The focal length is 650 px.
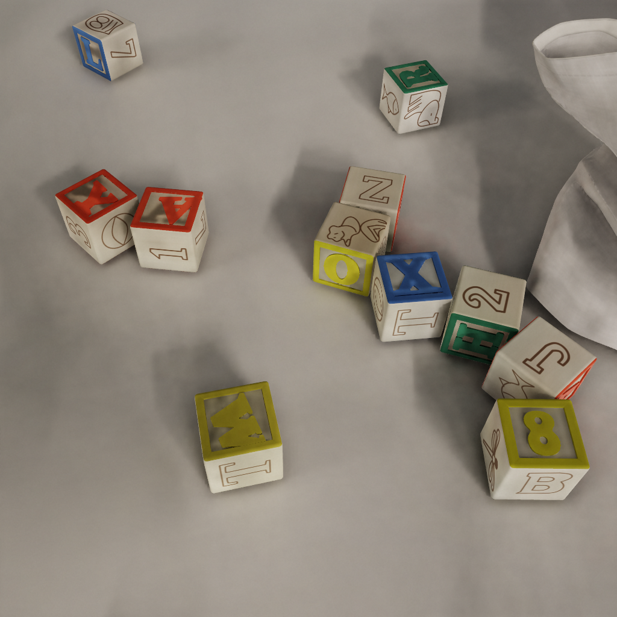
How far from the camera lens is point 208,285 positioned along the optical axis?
1.082 ft

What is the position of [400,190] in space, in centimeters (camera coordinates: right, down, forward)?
(4.8, -6.1, 33.2)

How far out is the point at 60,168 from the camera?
385 millimetres

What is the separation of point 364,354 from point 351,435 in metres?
0.043

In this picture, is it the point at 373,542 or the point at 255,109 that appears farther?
the point at 255,109

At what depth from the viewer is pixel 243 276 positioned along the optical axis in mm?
334

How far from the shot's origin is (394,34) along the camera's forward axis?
48.9 centimetres

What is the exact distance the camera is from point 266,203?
0.369 metres

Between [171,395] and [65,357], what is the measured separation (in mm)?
55

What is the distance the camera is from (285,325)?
315 mm

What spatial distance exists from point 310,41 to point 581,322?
299 millimetres

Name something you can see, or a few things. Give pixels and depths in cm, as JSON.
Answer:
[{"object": "letter block", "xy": [229, 444], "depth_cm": 24.1}]

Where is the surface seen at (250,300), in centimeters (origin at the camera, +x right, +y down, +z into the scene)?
(-2.9, -0.4, 32.4)

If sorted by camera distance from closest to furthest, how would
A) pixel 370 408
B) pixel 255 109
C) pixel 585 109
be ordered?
pixel 370 408, pixel 585 109, pixel 255 109

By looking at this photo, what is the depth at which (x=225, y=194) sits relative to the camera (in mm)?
373

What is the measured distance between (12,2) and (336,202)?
0.360m

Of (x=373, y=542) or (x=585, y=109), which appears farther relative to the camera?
(x=585, y=109)

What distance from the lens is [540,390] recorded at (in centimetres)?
26.2
